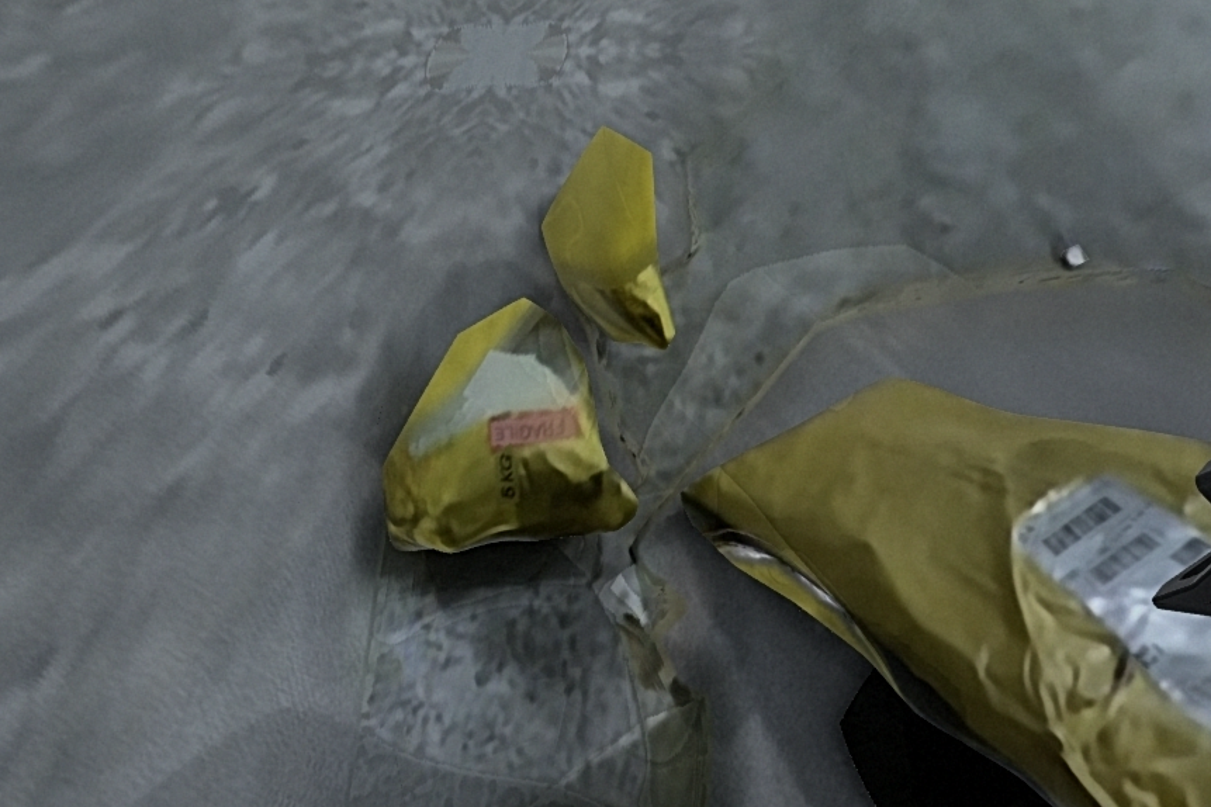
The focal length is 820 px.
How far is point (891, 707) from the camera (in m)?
0.59
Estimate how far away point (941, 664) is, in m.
0.51
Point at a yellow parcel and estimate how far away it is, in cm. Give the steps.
Location: (535, 464)
Edge pixels: (382, 486), (594, 404)
Span in the image = sqrt((594 - 382)**2 + (486 - 404)**2) = 227 px
Actual span ~ 18.7 cm
Depth = focal length * actual span / span in the image = 820 * 18.7 / 227 = 67.6 cm
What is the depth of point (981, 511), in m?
0.57
